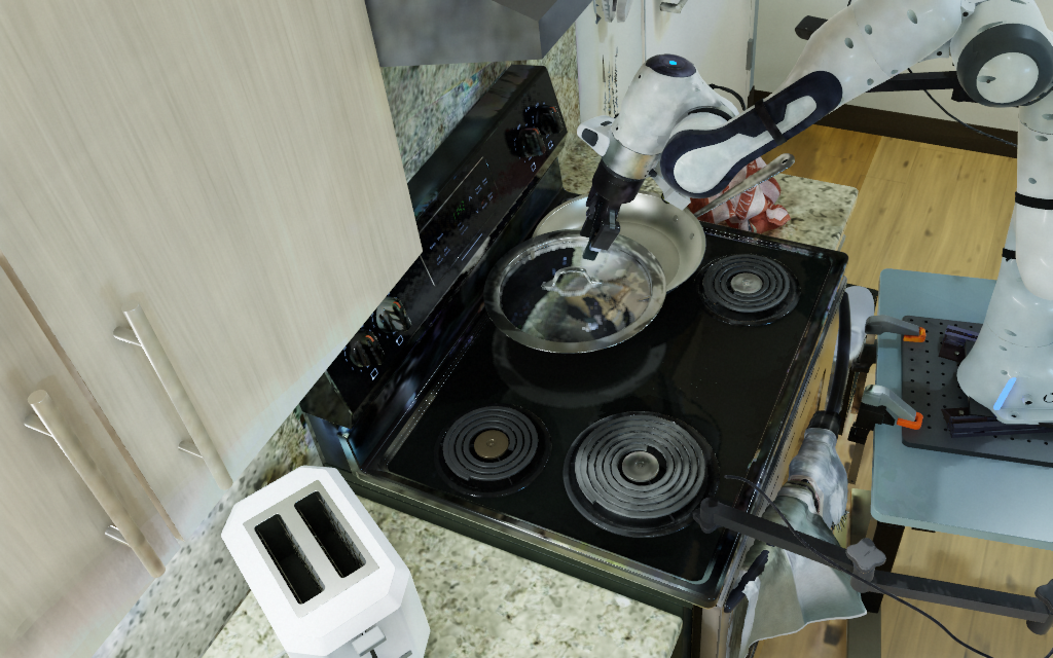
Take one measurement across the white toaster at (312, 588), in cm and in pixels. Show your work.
Actual size ~ 17.7 cm
Opposite edges: (266, 615), (391, 545)
Size in pixels = sqrt((391 - 266)**2 + (615 - 545)**2) = 143 px
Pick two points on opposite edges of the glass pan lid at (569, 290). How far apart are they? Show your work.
Actual size ~ 31.4 cm
Opposite edges: (483, 290), (666, 290)
Size in pixels = 666 - 483 = 183 px
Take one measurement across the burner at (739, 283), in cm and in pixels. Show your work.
Actual size ~ 14.9 cm
Opposite edges: (703, 283), (789, 283)
Size in pixels = 789 - 703 = 86 px
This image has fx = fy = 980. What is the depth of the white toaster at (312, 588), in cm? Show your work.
Depth = focal length * actual size / size in pixels = 980 * 17.7 / 143 = 121.3 cm
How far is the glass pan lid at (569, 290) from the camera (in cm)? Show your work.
Depth = focal length * actual size / size in pixels = 980 * 31.4 / 183 = 168.2 cm
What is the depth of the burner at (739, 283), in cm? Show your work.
Depth = focal length * actual size / size in pixels = 980 * 14.9 / 86 = 169.8 cm
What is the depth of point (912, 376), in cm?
170.7
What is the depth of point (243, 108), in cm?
76.5
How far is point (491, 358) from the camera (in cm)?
168.0
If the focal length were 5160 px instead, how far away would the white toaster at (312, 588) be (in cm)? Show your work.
Depth = focal length * actual size / size in pixels = 5160 * 17.7 / 143 = 638.7 cm
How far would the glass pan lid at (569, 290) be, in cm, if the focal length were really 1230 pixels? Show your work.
Depth = focal length * actual size / size in pixels = 1230 * 31.4 / 183 = 211.0 cm
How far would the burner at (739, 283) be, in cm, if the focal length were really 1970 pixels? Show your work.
Depth = focal length * actual size / size in pixels = 1970 * 14.9 / 86 = 341.3 cm
